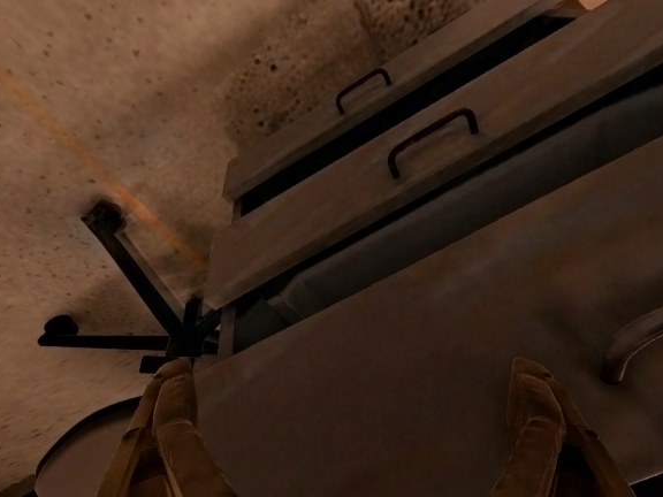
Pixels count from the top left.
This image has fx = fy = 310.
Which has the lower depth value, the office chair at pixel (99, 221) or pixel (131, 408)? pixel (131, 408)
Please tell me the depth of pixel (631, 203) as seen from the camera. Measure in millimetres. approximately 168 mm
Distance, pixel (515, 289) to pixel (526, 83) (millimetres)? approximately 273 mm
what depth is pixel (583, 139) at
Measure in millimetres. approximately 437 mm
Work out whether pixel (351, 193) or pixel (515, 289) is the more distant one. pixel (351, 193)
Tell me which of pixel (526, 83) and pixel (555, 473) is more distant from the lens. pixel (526, 83)
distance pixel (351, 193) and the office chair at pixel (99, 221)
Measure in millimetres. approximately 628 mm
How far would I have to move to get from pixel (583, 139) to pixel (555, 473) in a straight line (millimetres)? approximately 518 mm
